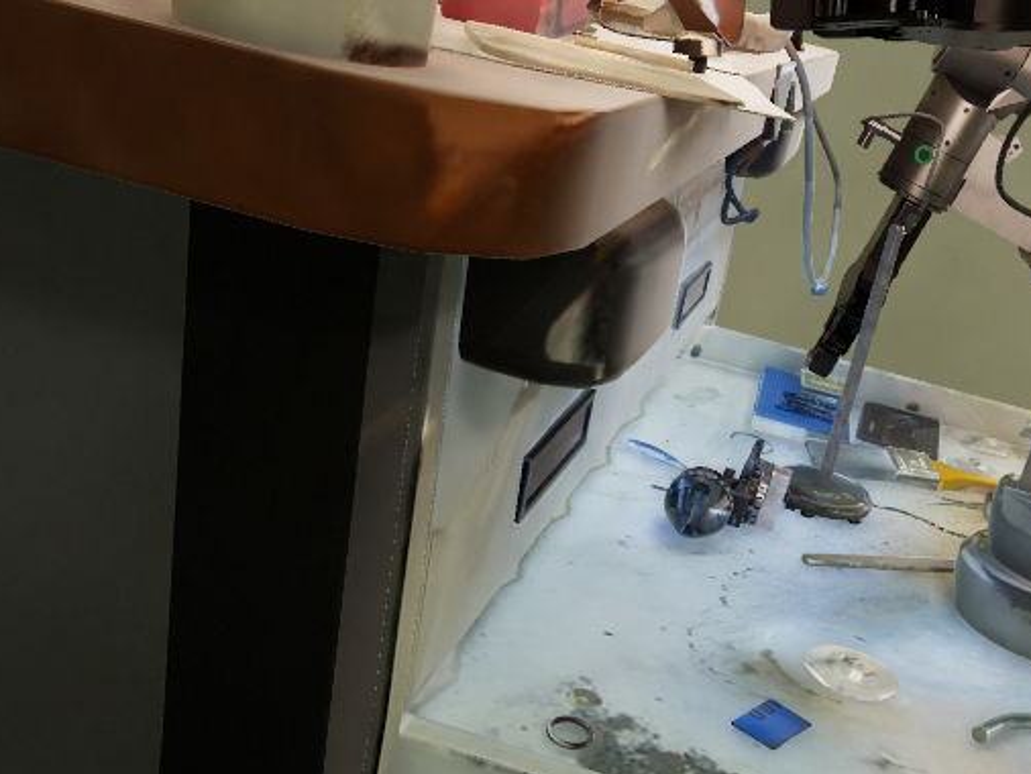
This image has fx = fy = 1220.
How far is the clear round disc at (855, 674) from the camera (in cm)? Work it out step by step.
Physical size ≈ 5.0 cm
Edges: (804, 657), (898, 688)
Apparent size = √((898 - 804)² + (688 - 657)²) = 99 px
Distance = focal length × physical size / apparent size = 1220 × 5.0 / 99 = 61.6 cm
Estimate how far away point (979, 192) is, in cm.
89.2
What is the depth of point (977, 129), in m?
0.87
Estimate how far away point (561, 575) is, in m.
0.67
